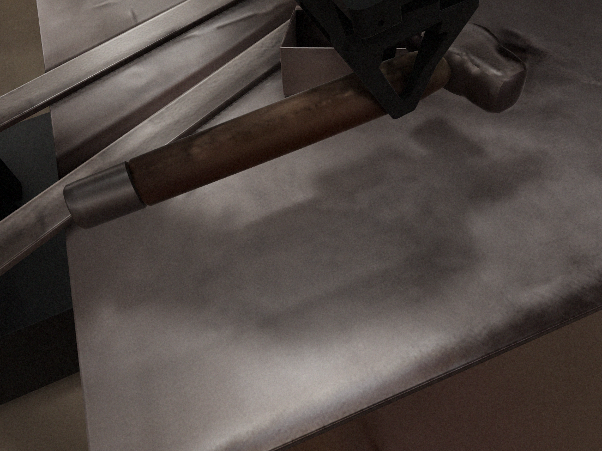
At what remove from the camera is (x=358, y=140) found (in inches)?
14.37

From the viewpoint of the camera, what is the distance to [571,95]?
367 millimetres

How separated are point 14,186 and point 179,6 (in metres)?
0.74

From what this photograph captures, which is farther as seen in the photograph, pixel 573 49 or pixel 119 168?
pixel 573 49

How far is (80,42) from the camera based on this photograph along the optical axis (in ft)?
1.63

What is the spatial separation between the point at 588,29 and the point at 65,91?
17.71 inches

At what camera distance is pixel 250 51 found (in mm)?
431

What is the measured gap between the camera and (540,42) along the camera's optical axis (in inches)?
16.04

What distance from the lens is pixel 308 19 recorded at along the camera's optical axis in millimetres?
411

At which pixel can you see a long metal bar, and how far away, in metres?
(46,91), 0.438 metres

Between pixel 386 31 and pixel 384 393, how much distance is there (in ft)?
0.57

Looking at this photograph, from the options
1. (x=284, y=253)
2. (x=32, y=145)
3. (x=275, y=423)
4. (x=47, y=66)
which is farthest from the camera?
(x=32, y=145)

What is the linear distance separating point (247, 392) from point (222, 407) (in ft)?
0.05

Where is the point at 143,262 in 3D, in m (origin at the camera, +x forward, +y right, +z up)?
(0.322, -0.102, -0.024)

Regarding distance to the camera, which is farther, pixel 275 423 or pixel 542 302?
pixel 542 302

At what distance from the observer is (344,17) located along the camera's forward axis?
0.696 feet

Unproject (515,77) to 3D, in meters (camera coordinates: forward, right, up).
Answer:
(0.266, 0.114, 0.079)

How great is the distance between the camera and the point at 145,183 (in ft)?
0.85

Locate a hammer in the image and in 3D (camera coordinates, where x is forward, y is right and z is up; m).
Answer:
(265,130), at (0.266, -0.019, 0.051)
